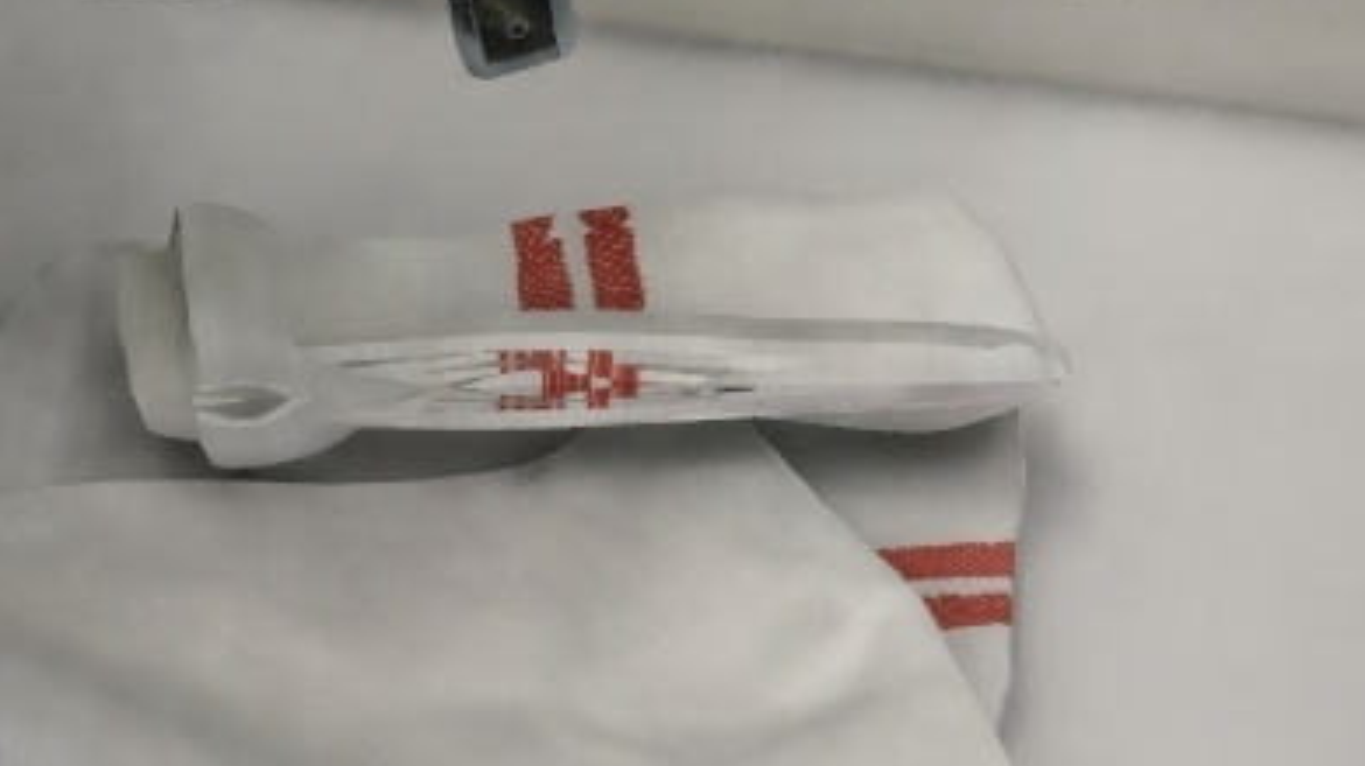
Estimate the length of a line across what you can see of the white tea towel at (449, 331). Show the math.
Real size ≈ 18.5 cm
Edge pixels: (119, 337), (1038, 321)
Size in the image = sqrt((1038 - 119)^2 + (337 - 321)^2) = 919 px
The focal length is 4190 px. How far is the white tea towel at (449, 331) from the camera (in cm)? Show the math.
Distance = focal length * real size / size in the image = 4190 * 18.5 / 919 = 84.3 cm
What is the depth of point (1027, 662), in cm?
84.6
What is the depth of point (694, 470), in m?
0.864
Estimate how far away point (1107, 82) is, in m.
1.023
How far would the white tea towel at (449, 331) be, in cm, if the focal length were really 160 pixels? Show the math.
Distance = focal length * real size / size in the image = 160 * 18.5 / 919 = 3.2 cm
